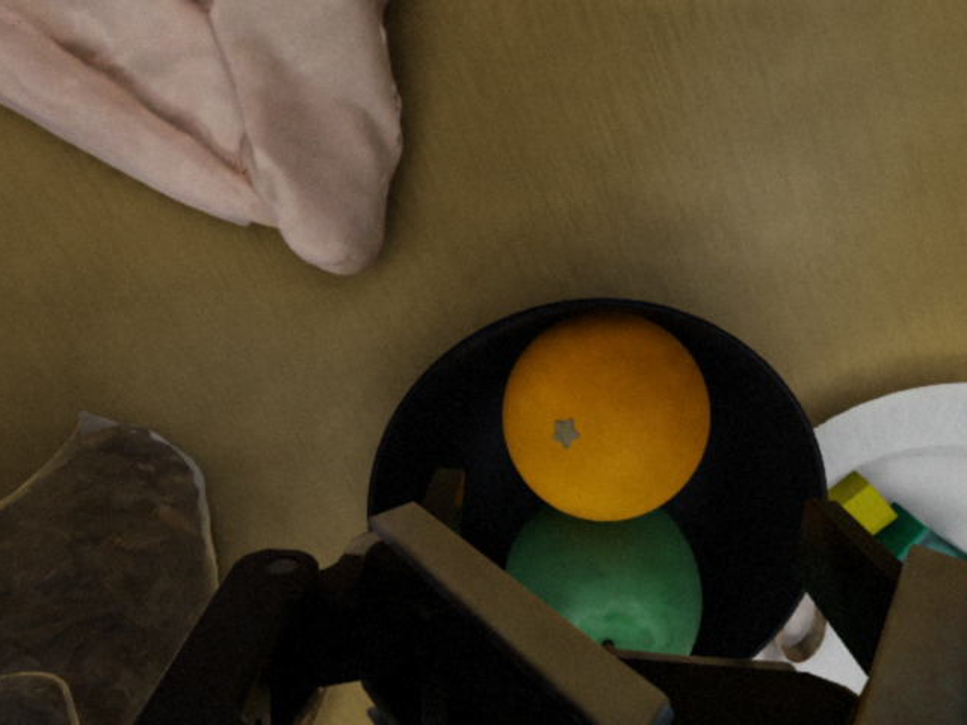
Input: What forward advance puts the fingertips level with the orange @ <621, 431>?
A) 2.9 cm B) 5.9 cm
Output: A
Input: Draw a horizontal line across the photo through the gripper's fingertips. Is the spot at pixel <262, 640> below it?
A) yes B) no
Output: A
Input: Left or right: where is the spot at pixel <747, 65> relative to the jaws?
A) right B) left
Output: A
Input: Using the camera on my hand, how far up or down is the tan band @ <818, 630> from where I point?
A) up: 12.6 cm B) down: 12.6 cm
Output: B
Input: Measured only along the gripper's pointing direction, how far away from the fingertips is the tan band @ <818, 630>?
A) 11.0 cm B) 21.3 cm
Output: A
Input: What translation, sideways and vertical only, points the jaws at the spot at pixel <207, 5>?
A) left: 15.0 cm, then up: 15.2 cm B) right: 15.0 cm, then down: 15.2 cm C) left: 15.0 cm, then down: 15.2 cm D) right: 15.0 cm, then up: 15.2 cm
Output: A
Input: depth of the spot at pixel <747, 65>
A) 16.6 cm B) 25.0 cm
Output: B
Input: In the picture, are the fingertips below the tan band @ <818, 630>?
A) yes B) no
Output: B
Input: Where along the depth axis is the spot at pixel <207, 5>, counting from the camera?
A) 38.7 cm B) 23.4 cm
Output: B
